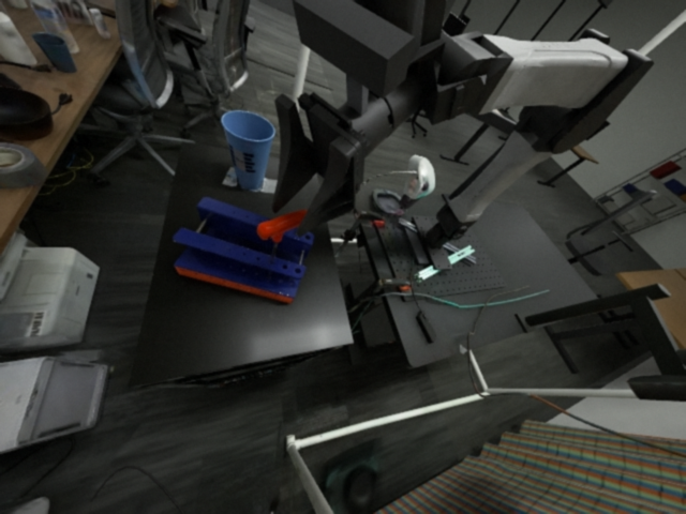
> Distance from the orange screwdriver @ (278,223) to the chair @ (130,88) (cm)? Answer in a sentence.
The distance is about 158.7 centimetres.
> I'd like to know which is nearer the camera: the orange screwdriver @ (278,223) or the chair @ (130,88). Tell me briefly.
Closer: the orange screwdriver
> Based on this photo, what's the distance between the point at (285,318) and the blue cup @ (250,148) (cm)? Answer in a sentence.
It comes to 31.8 centimetres.
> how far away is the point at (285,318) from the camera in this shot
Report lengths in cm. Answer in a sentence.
That's 37.1 centimetres.
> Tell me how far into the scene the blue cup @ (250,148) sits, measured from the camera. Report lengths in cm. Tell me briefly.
38.6 centimetres or so.
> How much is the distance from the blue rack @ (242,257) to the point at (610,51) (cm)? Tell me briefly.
About 53.4 centimetres apart.
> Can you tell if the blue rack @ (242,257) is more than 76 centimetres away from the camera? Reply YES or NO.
NO
